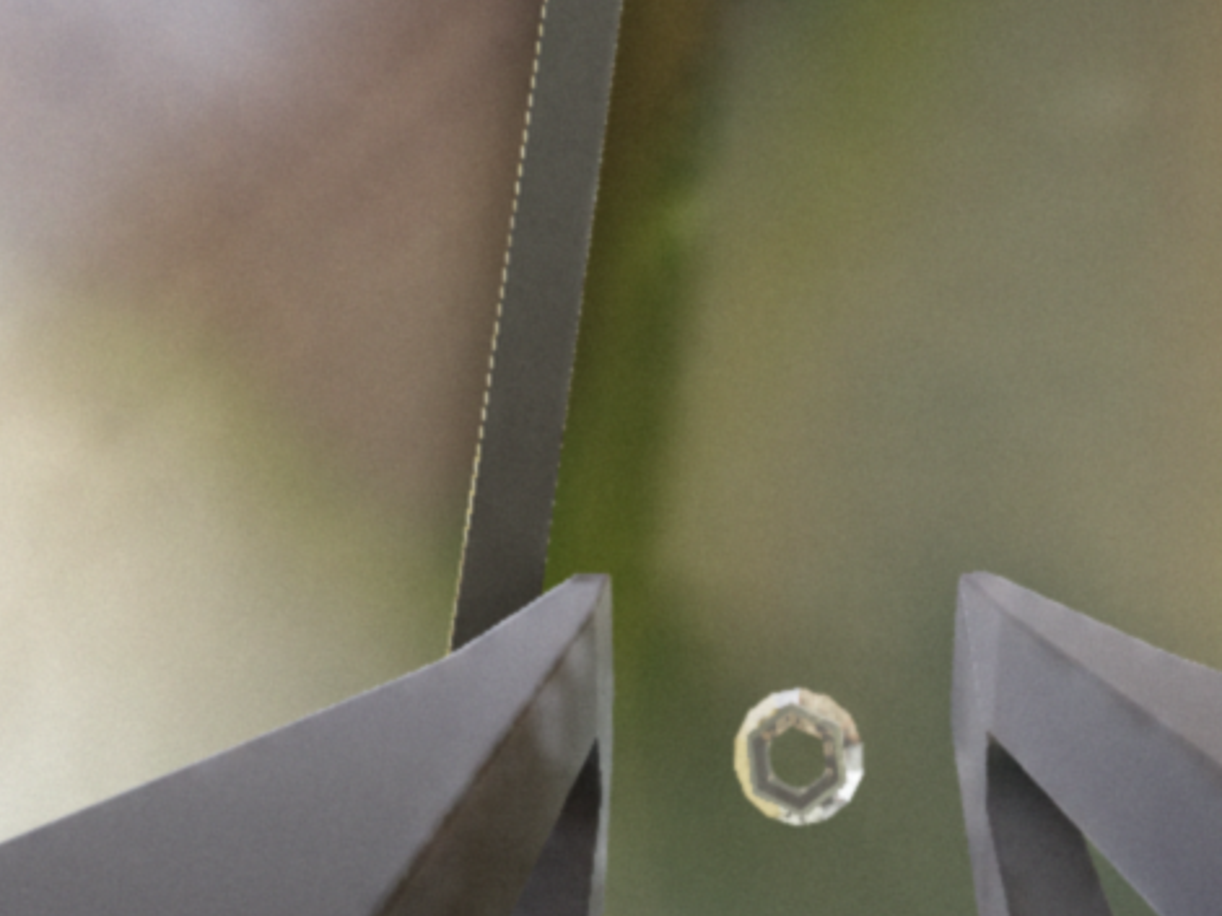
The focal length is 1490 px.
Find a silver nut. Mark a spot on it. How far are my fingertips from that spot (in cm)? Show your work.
Where the fingertips would meet: pixel (783, 643), depth ~ 12.4 cm
Silver nut: pixel (847, 740), depth ~ 13.0 cm
Ahead = object depth - fingertip depth = 13.0 - 12.4 = 0.6 cm
Right of the fingertips ~ 0.6 cm
Down from the fingertips ~ 1.0 cm
Straight-line distance = sqrt(ahead**2 + right**2 + down**2) = sqrt(0.6**2 + 0.6**2 + 1.0**2) = 1.3 cm
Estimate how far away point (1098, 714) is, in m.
0.083
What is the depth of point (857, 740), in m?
0.130
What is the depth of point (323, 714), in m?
0.075
